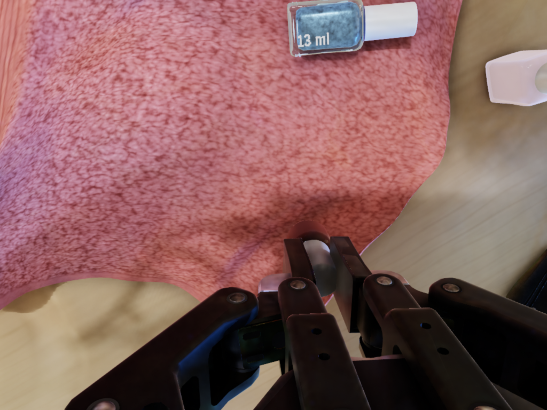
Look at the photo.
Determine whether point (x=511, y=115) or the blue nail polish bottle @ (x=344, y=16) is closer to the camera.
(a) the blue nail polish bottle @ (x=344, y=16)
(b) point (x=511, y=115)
(a) the blue nail polish bottle @ (x=344, y=16)

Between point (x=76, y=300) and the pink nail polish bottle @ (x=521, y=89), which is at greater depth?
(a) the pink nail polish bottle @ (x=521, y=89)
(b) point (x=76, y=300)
(b) point (x=76, y=300)

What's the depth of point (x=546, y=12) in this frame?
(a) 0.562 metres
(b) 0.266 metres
(b) 0.266 metres

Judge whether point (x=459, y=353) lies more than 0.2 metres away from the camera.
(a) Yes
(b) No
(b) No

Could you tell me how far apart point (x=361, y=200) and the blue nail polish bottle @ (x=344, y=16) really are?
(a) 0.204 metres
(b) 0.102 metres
(b) 0.102 metres

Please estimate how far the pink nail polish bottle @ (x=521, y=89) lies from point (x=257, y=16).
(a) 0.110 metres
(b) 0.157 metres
(b) 0.157 metres

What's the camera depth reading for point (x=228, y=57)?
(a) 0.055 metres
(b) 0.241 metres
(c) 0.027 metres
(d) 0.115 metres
(b) 0.241 metres

